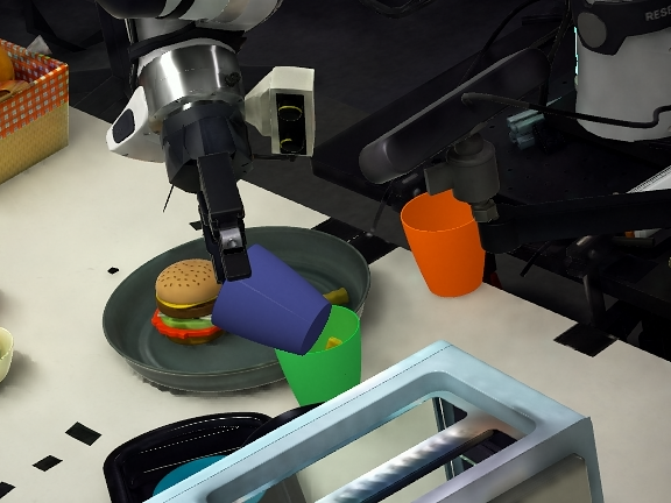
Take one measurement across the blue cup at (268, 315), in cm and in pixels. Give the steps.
Real size ≈ 6.8 cm
Edge pixels: (255, 342), (292, 268)
Size in pixels = √((292 − 255)² + (342 − 268)²) = 83 px
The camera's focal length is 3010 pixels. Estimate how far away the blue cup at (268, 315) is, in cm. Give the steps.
Depth = focal length × real size / size in pixels = 3010 × 6.8 / 83 = 246.6 cm
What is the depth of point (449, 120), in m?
2.161
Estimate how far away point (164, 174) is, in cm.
307.2
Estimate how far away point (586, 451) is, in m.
2.200
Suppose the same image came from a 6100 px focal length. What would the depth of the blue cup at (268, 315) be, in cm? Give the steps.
Depth = focal length × real size / size in pixels = 6100 × 6.8 / 83 = 499.8 cm
